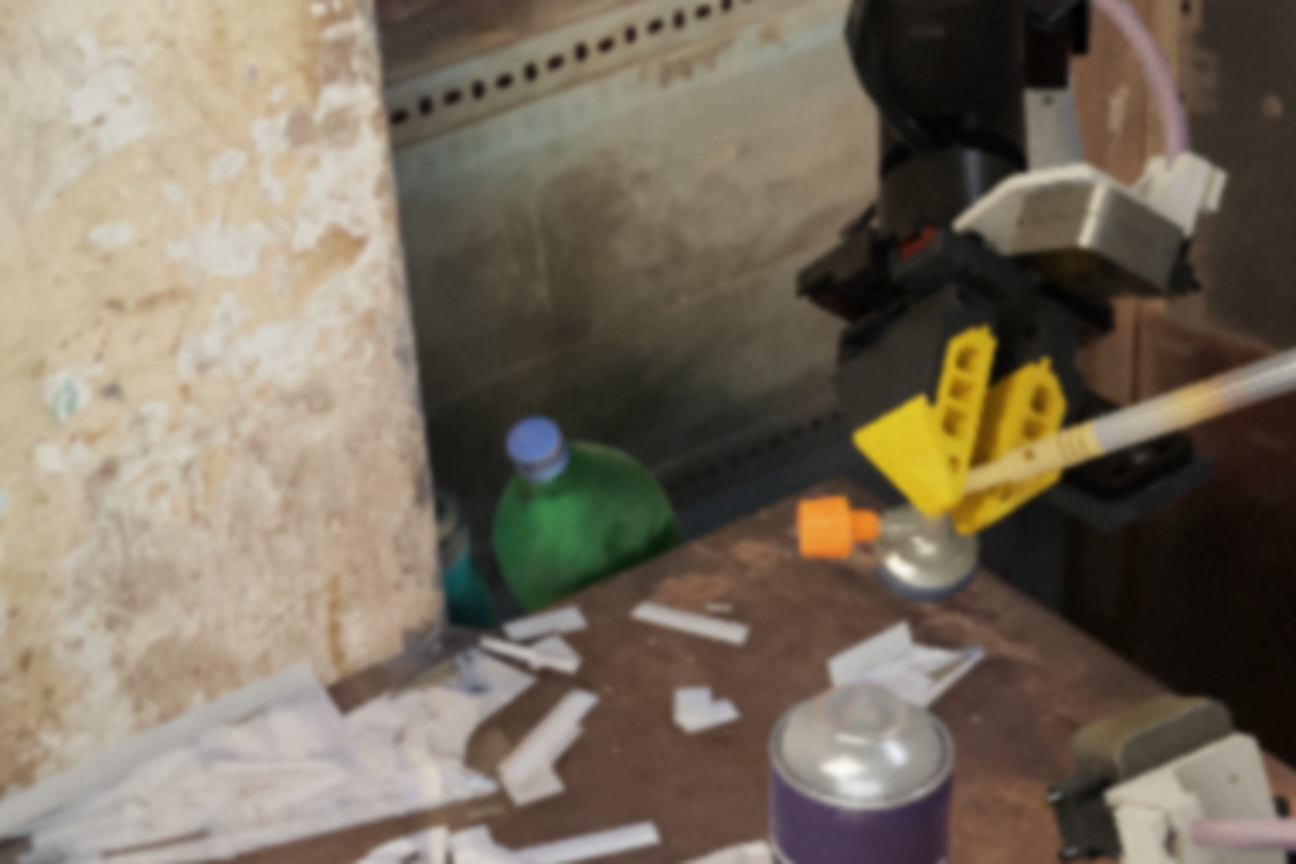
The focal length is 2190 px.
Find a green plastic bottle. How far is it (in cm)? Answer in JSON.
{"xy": [542, 522], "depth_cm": 114.9}
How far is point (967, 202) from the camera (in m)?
0.806
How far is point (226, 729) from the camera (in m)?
1.044
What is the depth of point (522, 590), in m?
1.188
